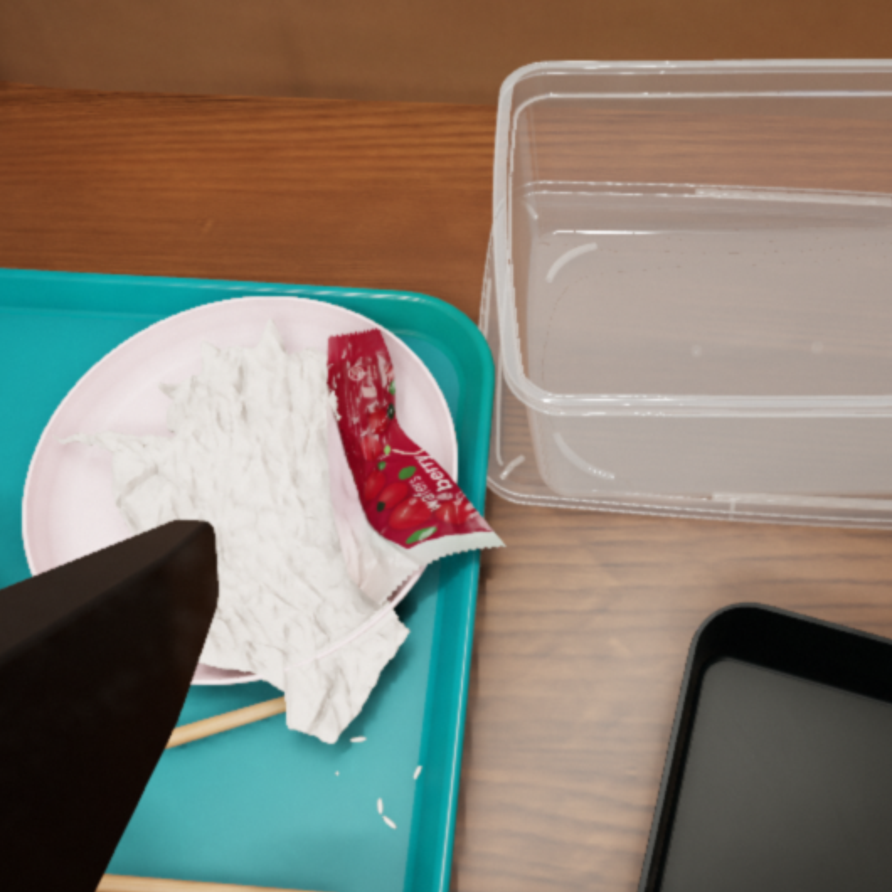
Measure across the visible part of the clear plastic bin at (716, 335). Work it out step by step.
True size ≈ 19.8 cm
Opposite edges: (777, 59), (777, 494)
Size in pixels = 494 − 59 = 435 px
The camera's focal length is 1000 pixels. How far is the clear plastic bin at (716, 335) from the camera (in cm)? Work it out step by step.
Distance from the camera = focal length × true size / size in pixels = 1000 × 19.8 / 435 = 45.5 cm
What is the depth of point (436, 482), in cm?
42.4
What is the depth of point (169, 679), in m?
0.097
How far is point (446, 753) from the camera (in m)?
0.379
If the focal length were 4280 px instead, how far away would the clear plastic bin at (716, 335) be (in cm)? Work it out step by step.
Distance from the camera = focal length × true size / size in pixels = 4280 × 19.8 / 435 = 194.8 cm
